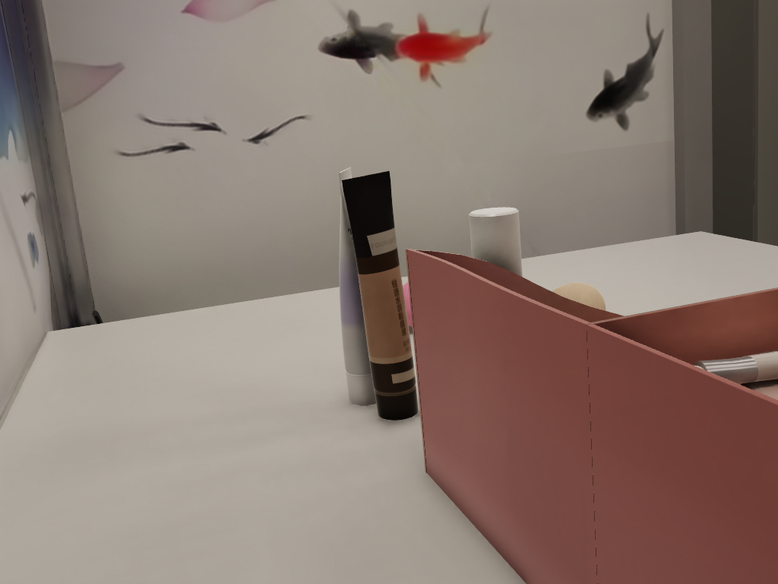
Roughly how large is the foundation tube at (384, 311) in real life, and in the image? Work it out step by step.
Real size ≈ 12.3 cm
Endpoints: (365, 175), (396, 392)
Size in the image = √((396 − 365)² + (392 − 175)²) = 219 px
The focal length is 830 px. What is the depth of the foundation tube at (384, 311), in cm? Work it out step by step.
Distance from the camera = focal length × real size / size in the image = 830 × 12.3 / 219 = 46.6 cm
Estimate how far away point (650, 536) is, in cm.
22.2
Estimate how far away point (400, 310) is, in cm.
46.9
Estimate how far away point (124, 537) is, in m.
0.373
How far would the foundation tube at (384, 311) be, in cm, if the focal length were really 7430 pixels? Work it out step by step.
Distance from the camera = focal length × real size / size in the image = 7430 × 12.3 / 219 = 417.3 cm
